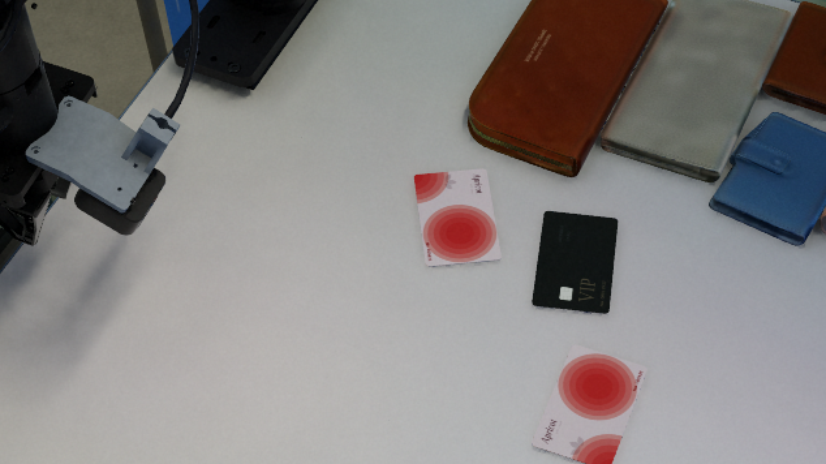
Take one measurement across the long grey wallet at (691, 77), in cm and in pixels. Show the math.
Physical size ≈ 9.8 cm
Endpoints: (642, 55), (752, 106)
Size in pixels = √((752 - 642)² + (106 - 55)²) = 121 px
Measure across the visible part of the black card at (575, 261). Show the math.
Physical size ≈ 5.4 cm
Endpoints: (538, 257), (613, 266)
Size in pixels = √((613 - 538)² + (266 - 257)²) = 76 px
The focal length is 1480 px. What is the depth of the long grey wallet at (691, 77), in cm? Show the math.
Depth = focal length × physical size / size in pixels = 1480 × 9.8 / 121 = 119.9 cm
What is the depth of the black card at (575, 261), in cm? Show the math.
Depth = focal length × physical size / size in pixels = 1480 × 5.4 / 76 = 105.2 cm
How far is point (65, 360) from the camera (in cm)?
99.8
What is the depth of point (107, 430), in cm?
96.7
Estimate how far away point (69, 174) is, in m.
0.89
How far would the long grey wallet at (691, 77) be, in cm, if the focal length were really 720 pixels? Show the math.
Depth = focal length × physical size / size in pixels = 720 × 9.8 / 121 = 58.3 cm
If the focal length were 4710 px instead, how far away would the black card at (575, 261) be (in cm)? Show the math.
Depth = focal length × physical size / size in pixels = 4710 × 5.4 / 76 = 334.7 cm
